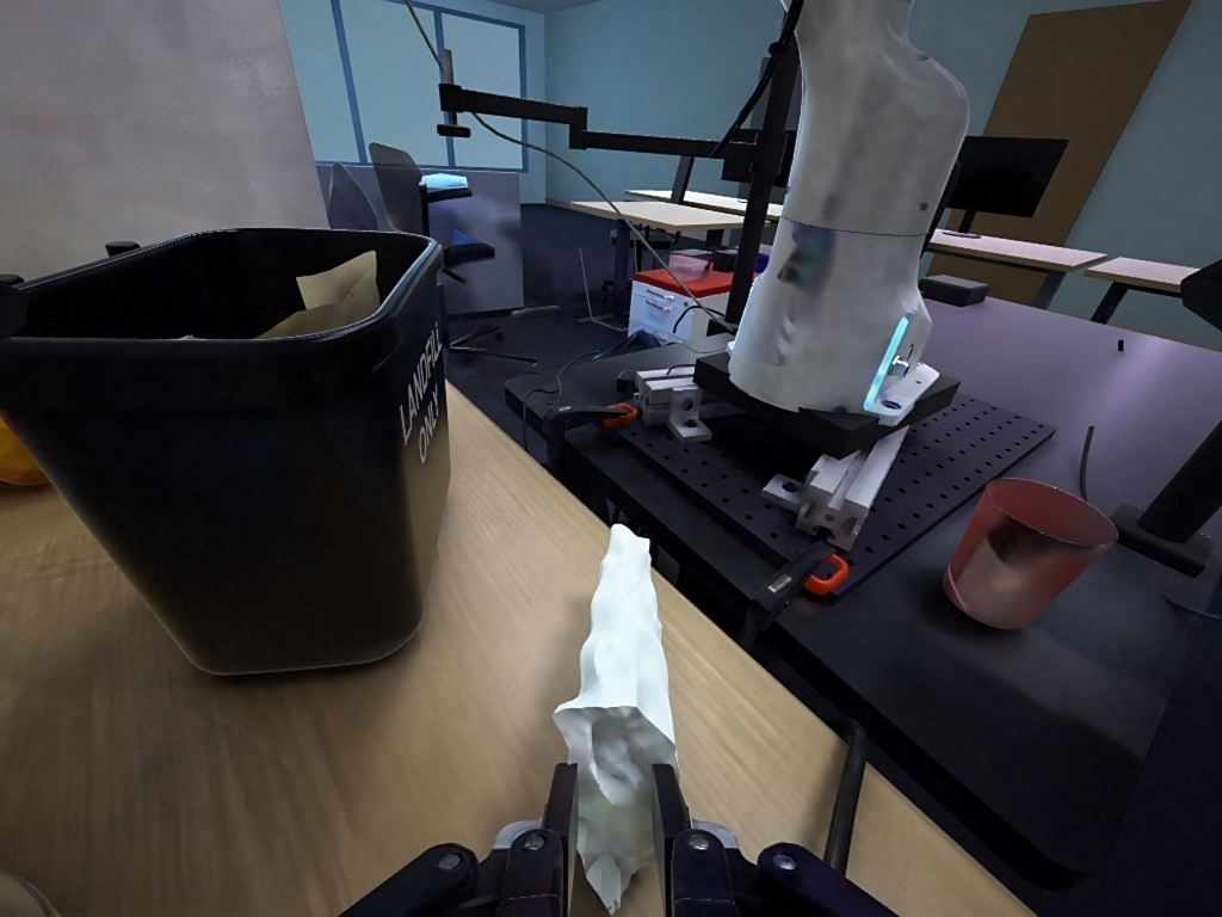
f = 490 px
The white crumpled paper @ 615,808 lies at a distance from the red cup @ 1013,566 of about 29.4 centimeters.
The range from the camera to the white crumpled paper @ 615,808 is 15.7 centimeters.
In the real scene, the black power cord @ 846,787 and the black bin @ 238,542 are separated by 24.1 centimeters, point to point.
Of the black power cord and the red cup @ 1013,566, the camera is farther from the red cup.
